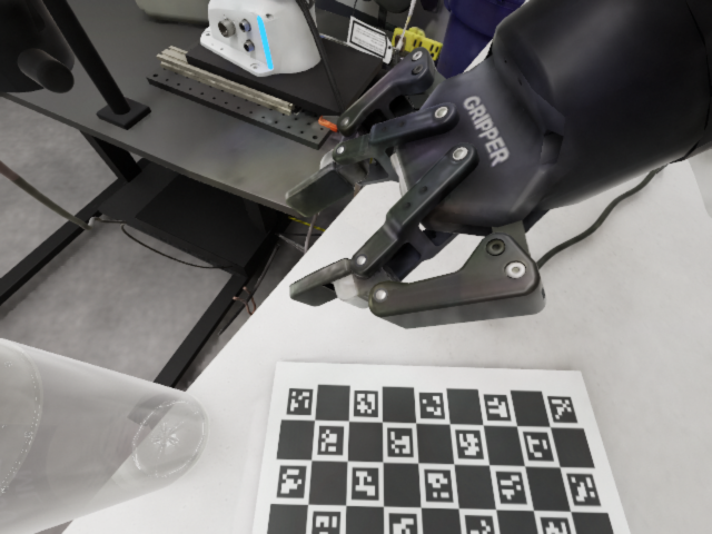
Which is nearest the camera out of pixel 111,512 and pixel 645,498? Answer: pixel 111,512
If you measured straight from pixel 303,299 to pixel 522,462 with a ruler, what would you get, in centimetres? Leave out the unit. Answer: 25.0
distance camera pixel 303,299
I need it in centimetres. Leave out the unit. Answer: 15.4
the depth at pixel 25,63, in centimetres? Leave out the unit. Answer: 9.1
what depth is pixel 298,290 at
I need it in centimetres. Leave out the unit. Answer: 14.8
Would pixel 30,62 be farther from the viewpoint than pixel 522,462? Reply YES or NO. Answer: NO
I want to know how far pixel 111,512 is from pixel 30,62. I need it in centimetres. Leave out the unit. Answer: 30.7
